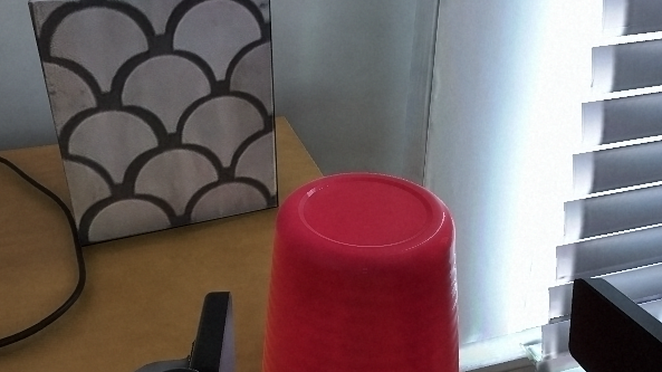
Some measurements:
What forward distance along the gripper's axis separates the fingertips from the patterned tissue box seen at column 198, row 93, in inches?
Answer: Around 6.0 in.
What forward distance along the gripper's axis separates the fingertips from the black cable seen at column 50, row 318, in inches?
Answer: Around 3.4 in.
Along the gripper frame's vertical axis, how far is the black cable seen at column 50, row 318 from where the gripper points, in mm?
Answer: 52 mm down.
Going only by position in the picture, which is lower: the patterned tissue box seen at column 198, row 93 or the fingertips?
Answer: The fingertips.
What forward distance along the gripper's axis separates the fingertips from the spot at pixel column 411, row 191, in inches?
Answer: Around 1.4 in.
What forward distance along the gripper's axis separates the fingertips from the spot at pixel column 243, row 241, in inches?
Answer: Around 5.9 in.
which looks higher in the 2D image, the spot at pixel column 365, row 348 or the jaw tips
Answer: The jaw tips.
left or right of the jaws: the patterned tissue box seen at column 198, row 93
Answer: Left.
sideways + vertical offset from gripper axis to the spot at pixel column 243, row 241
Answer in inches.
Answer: 1.9 in to the left / 1.6 in down.
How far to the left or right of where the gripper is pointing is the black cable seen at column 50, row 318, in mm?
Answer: 129 mm to the left.
